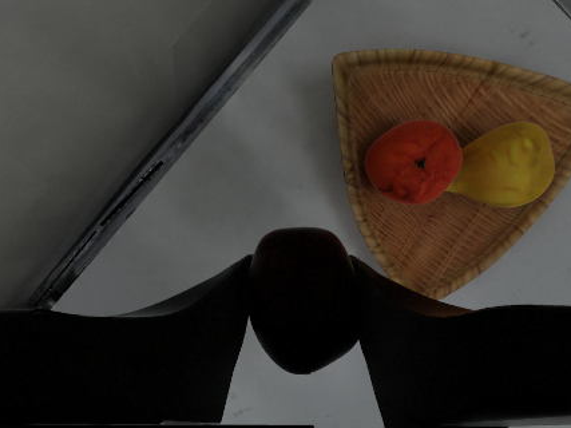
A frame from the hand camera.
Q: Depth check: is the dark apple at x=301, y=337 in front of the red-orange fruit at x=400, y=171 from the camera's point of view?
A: yes
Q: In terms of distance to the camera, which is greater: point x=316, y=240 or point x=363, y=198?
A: point x=363, y=198
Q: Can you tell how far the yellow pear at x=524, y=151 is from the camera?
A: 14.4 cm
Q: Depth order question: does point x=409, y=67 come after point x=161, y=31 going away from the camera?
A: no
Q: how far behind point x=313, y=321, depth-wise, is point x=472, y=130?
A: 10.6 cm
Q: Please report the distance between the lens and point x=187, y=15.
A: 20.9 cm
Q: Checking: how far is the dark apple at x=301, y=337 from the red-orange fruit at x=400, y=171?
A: 12.5 cm
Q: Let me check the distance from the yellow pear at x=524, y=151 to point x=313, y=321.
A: 18.5 cm
